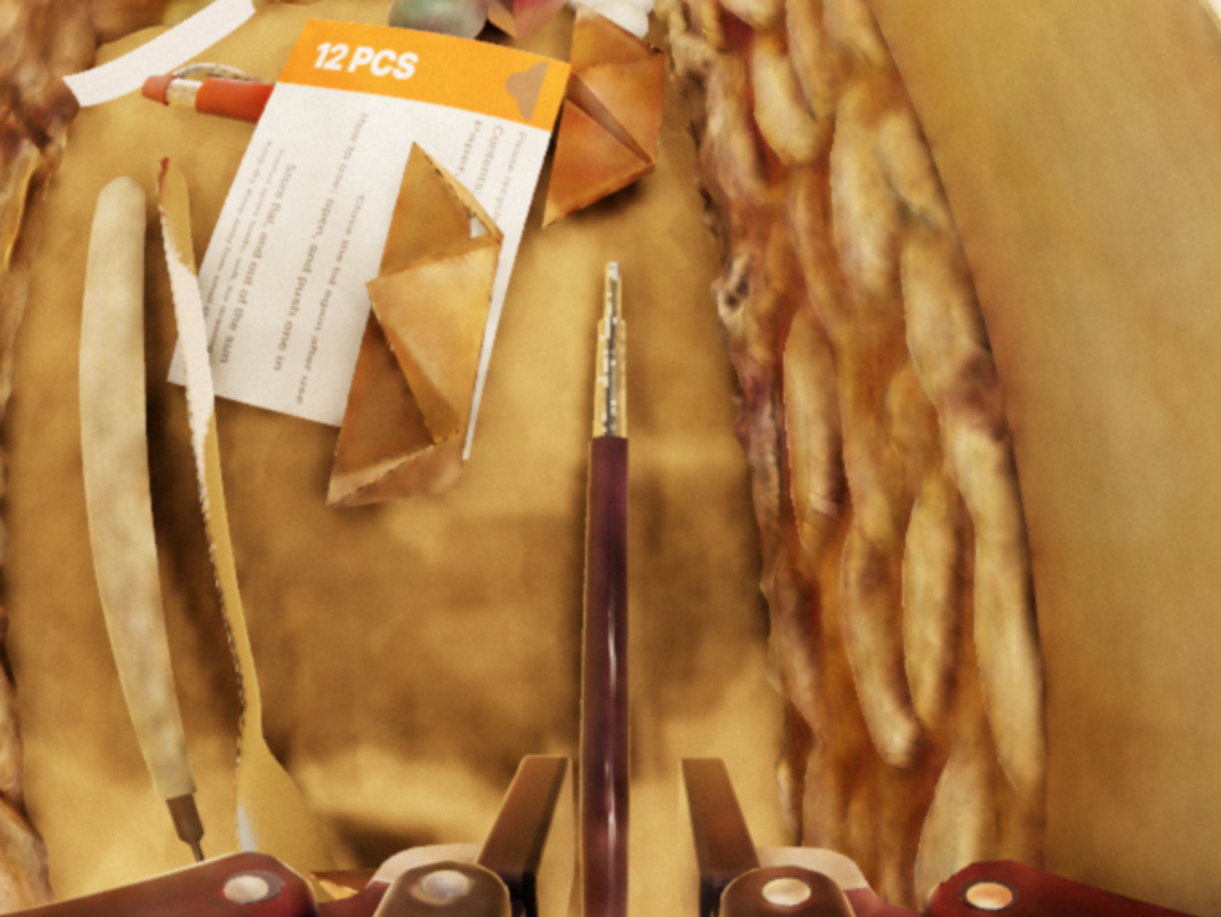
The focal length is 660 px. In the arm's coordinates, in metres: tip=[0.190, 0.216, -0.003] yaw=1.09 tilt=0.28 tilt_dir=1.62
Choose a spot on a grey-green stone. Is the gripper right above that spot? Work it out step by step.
Grey-green stone: at (452, 9)
Where the gripper would land: (609, 793)
Error right in the image ~ -0.038 m
Error up in the image ~ 0.159 m
Image right, in the arm's axes = (cos(yaw), sin(yaw)) = (cos(1.09), sin(1.09)) = (0.462, 0.887)
Image up, in the arm's axes = (-sin(yaw), cos(yaw)) = (-0.887, 0.462)
Move = error right * image right + error up * image up = -0.038 * (0.462, 0.887) + 0.159 * (-0.887, 0.462) = (-0.159, 0.040) m
Goal = tip + move = (0.190, 0.216) + (-0.159, 0.040) = (0.031, 0.256) m
Length of the move = sqrt((-0.159)**2 + 0.040**2) = 0.164 m
Lined up (within 0.02 m)? 0.164 >= 0.02, so no
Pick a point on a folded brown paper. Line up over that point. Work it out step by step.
Folded brown paper: at (397, 435)
Where the gripper would land: (609, 793)
Error right in the image ~ -0.037 m
Error up in the image ~ 0.062 m
Image right, in the arm's axes = (cos(yaw), sin(yaw)) = (cos(1.09), sin(1.09)) = (0.462, 0.887)
Image up, in the arm's axes = (-sin(yaw), cos(yaw)) = (-0.887, 0.462)
Move = error right * image right + error up * image up = -0.037 * (0.462, 0.887) + 0.062 * (-0.887, 0.462) = (-0.072, -0.004) m
Goal = tip + move = (0.190, 0.216) + (-0.072, -0.004) = (0.118, 0.212) m
Length of the move = sqrt((-0.072)**2 + (-0.004)**2) = 0.072 m
Lined up before the move (within 0.02 m)? 0.072 >= 0.02, so no
